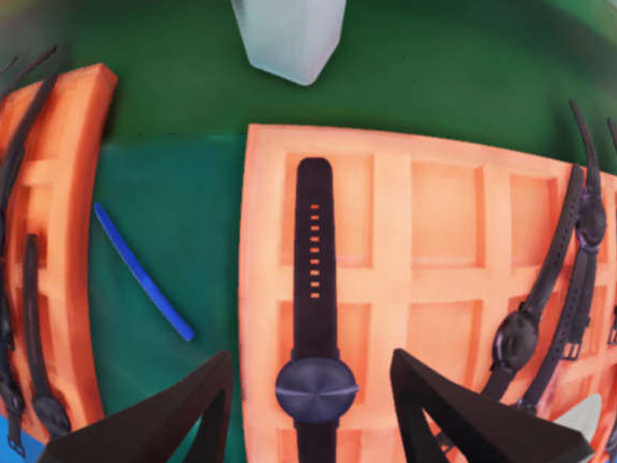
[request] Seen from my wrist camera, is the black watch at pixel (317, 413) above or below my line, and how far in mm?
[reply] down: 61
[request] Seen from my wrist camera, is the spot at pixel (358, 195) above or below my line, and how far in mm?
[reply] up: 45
[request] Seen from my wrist camera, is the white bottle at pixel (296, 25) above or below my line, and how far in mm?
[reply] up: 140
